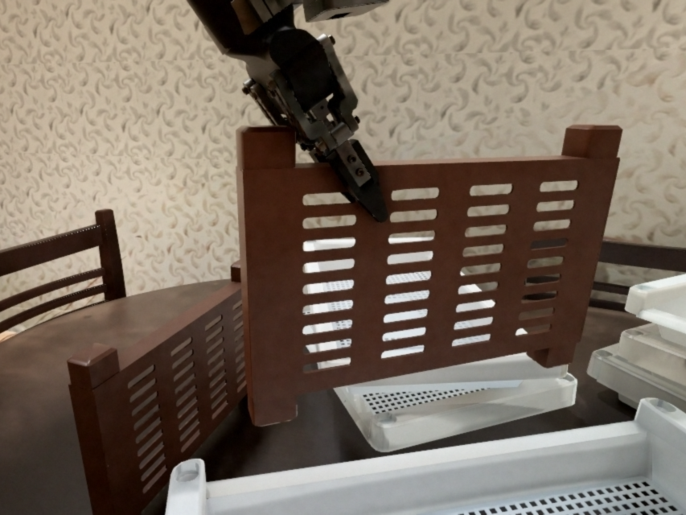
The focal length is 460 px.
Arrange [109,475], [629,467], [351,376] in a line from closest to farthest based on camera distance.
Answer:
[351,376]
[109,475]
[629,467]

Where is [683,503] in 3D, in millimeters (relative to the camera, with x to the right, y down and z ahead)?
(326, 236, 458)

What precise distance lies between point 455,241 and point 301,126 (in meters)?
0.152

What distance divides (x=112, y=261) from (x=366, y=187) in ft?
3.154

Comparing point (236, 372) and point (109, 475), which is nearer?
point (109, 475)

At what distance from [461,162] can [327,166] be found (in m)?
0.098

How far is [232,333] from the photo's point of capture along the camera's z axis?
23.28 inches

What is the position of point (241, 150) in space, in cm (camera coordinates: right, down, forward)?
(-6.1, -6.4, 26.9)

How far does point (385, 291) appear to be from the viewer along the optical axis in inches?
13.10

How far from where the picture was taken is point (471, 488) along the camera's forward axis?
44.7cm

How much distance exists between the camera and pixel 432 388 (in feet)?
1.950

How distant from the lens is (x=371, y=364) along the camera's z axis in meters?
0.349

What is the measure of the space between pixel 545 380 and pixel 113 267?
37.16 inches

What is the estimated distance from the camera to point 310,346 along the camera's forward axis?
0.754m

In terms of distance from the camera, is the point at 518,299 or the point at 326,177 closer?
the point at 326,177

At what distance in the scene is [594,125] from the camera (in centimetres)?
36.0

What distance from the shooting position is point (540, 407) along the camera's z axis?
2.012 ft
